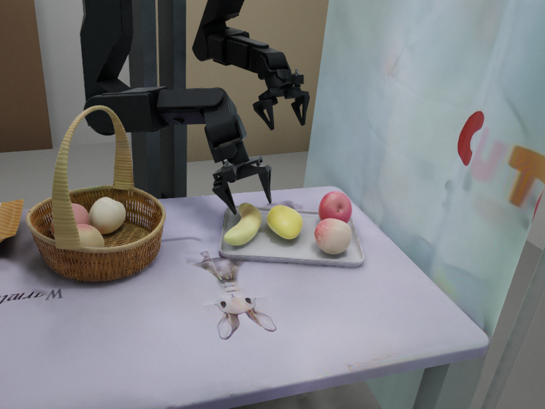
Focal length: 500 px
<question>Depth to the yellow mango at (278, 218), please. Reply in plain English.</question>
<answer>Approximately 107.1 centimeters.</answer>
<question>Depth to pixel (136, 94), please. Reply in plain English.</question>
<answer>Approximately 105.4 centimeters.</answer>
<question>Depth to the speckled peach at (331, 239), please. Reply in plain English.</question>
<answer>Approximately 102.7 centimeters.</answer>
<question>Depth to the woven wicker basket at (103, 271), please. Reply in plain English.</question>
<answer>Approximately 90.0 centimeters.</answer>
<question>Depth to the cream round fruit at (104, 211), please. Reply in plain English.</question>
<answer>Approximately 101.6 centimeters.</answer>
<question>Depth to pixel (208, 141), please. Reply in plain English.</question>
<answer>Approximately 104.3 centimeters.</answer>
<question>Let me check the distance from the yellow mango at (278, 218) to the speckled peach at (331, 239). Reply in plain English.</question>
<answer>Close to 12.4 centimeters.</answer>
